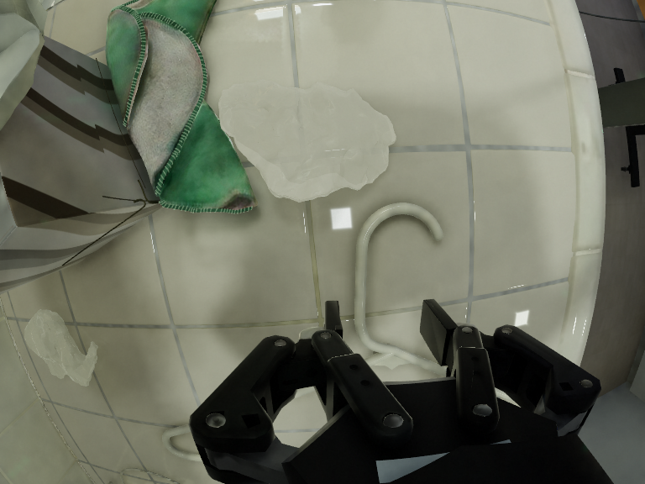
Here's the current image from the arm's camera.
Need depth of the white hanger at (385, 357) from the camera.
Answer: 210 millimeters
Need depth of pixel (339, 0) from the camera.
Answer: 167 millimeters
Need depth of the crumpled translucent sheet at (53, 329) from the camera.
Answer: 198 millimeters
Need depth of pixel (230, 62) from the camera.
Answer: 174 millimeters
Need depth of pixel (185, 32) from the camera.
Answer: 151 millimeters
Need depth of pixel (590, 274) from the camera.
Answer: 207 millimeters
